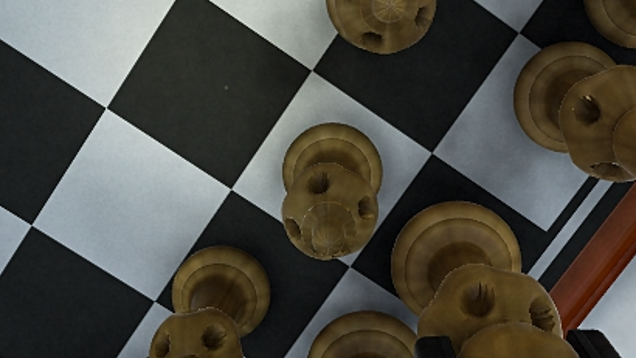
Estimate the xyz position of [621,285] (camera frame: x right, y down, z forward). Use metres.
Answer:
(0.092, 0.032, 0.254)

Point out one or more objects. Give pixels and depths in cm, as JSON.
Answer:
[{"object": "tan bishop", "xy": [605, 129], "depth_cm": 17.4}]

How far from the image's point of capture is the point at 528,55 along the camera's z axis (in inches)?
8.93

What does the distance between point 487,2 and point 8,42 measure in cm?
12.7

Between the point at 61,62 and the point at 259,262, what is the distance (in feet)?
0.25

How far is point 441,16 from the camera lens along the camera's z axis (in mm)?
225

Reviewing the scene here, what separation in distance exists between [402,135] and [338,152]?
0.81 inches

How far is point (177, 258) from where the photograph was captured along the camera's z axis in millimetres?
243

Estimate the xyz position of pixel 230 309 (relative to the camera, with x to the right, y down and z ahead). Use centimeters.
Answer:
(-2.2, 3.4, 22.3)

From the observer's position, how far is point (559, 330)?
17.3cm

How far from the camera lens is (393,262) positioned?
0.23m

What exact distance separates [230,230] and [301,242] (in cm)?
5.7

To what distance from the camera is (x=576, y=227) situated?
0.24 m

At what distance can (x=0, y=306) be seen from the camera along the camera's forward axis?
0.812 feet

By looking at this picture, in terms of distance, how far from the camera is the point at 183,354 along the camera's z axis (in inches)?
7.54
